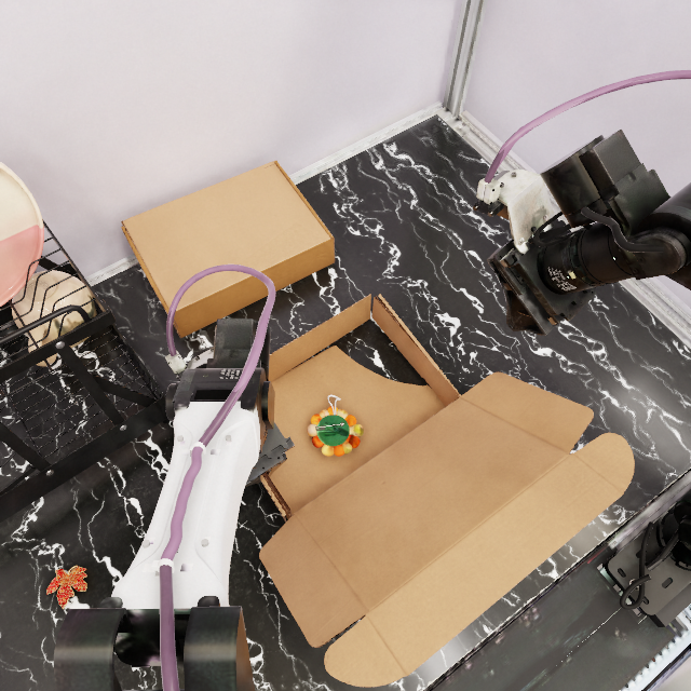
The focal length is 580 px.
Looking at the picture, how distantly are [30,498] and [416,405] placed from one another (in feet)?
1.621

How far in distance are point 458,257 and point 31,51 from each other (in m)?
0.619

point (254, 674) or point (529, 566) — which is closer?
point (529, 566)

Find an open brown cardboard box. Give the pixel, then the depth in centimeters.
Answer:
[355,532], 60.3 centimeters

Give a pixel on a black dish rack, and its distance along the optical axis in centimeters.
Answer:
(8, 493), 66.4 centimeters

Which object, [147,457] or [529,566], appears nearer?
[529,566]

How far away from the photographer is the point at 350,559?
0.574 metres

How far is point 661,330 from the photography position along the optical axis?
85.9 centimetres

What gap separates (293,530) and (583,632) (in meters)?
0.354

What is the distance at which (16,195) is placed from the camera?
0.594 m

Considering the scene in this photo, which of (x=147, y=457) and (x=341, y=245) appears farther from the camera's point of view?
(x=341, y=245)

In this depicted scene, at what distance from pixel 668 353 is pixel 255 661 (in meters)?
0.689

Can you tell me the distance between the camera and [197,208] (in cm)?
87.9

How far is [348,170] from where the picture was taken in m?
1.002

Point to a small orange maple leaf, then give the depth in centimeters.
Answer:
[81,586], 68.4 centimeters

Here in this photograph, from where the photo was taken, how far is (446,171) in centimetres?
100.3

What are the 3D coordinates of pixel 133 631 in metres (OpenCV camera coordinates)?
(-0.117, 0.157, 0.321)

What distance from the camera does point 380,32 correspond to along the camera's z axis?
0.926 meters

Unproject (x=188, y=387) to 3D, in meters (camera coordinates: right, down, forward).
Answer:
(-0.128, 0.034, 0.475)

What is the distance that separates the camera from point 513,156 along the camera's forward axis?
41.91 inches
